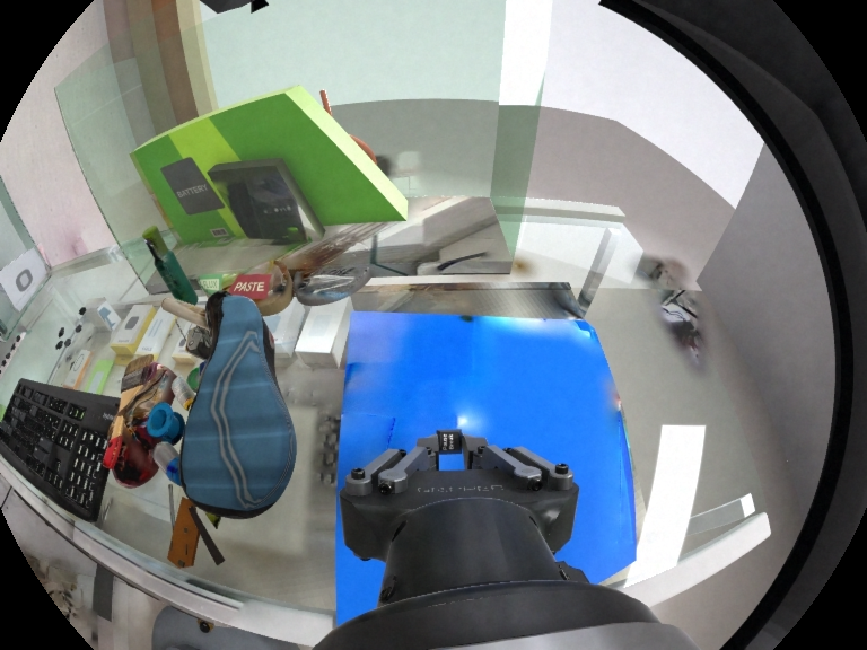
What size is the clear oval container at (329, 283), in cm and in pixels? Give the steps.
True size: about 9.8 cm
Opposite edges: (293, 290), (370, 279)
Apparent size = sqrt((370 - 293)^2 + (290 - 279)^2) = 78 px
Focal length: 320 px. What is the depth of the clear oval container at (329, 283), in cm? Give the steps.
Distance from the camera = focal length * true size / apparent size = 320 * 9.8 / 78 = 40.2 cm
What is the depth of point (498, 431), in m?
0.27
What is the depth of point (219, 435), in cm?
21.4
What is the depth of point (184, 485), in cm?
18.9
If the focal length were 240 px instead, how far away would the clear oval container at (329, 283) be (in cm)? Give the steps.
Distance from the camera = focal length * true size / apparent size = 240 * 9.8 / 78 = 30.2 cm
